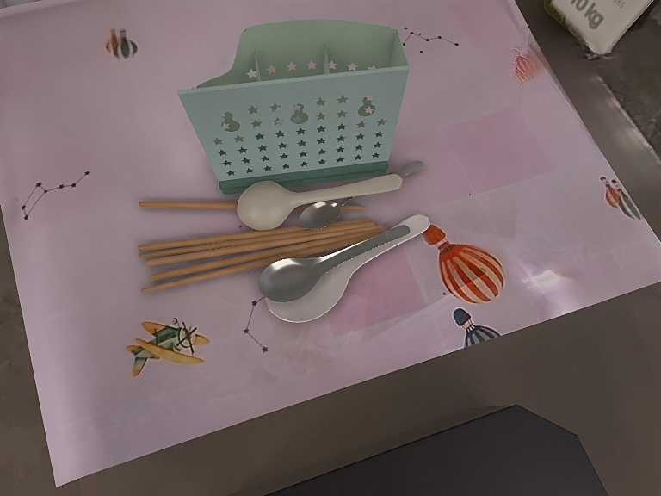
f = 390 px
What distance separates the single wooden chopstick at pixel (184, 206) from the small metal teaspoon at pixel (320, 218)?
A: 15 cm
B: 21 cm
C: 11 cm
A: 15 cm
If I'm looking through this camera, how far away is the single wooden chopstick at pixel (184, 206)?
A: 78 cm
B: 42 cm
B: 42 cm
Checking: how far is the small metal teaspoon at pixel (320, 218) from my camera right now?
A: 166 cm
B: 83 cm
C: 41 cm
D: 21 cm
C: 41 cm
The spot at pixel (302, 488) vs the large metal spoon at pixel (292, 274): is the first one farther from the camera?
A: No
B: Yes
B: Yes
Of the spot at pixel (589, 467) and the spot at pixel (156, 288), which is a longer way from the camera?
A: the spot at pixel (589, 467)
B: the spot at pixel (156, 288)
A: the spot at pixel (589, 467)
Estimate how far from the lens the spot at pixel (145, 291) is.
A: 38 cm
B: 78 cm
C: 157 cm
A: 38 cm
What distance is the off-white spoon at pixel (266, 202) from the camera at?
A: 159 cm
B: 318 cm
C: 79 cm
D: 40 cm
D: 40 cm
